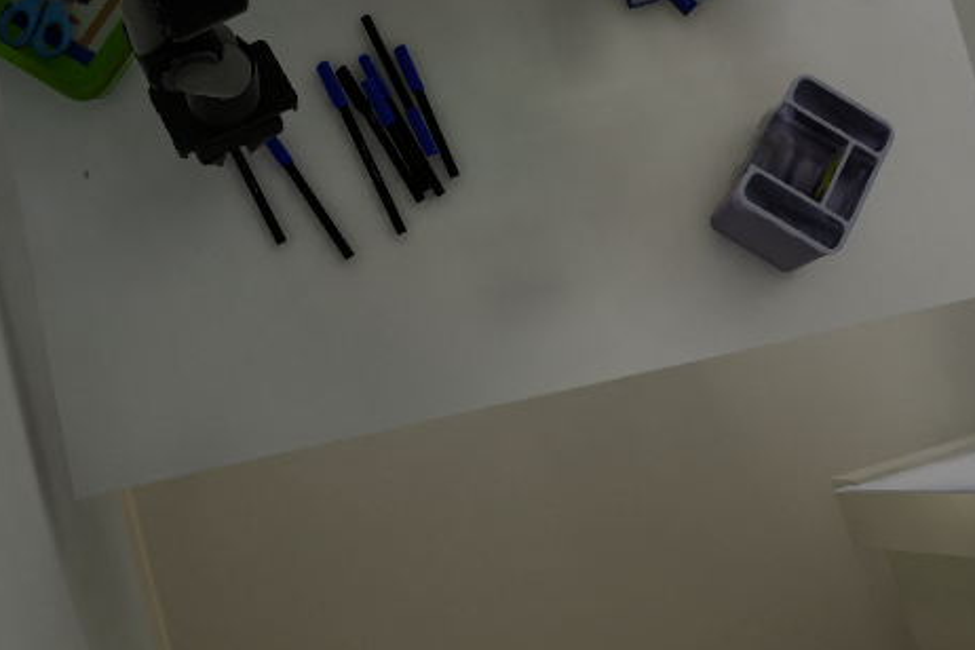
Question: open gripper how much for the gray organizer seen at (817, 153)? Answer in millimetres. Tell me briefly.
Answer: I'd put it at 110 millimetres.

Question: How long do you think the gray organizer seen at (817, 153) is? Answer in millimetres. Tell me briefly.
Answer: It's about 161 millimetres long.

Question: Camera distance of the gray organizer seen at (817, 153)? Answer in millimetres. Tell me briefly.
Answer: Around 1090 millimetres.

